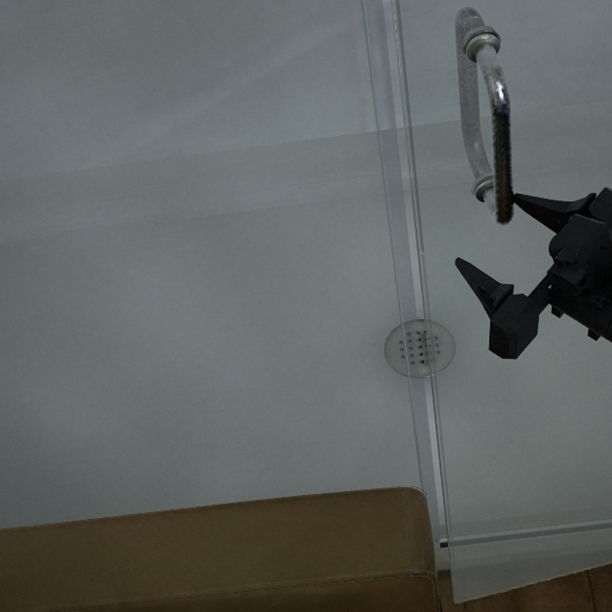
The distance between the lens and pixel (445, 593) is 254 centimeters.
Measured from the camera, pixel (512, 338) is 157 centimeters away.
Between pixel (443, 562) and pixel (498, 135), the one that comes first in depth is pixel (498, 135).
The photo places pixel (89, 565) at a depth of 181 centimeters.
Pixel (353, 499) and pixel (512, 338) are 34 centimeters apart.
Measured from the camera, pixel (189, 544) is 182 centimeters away.
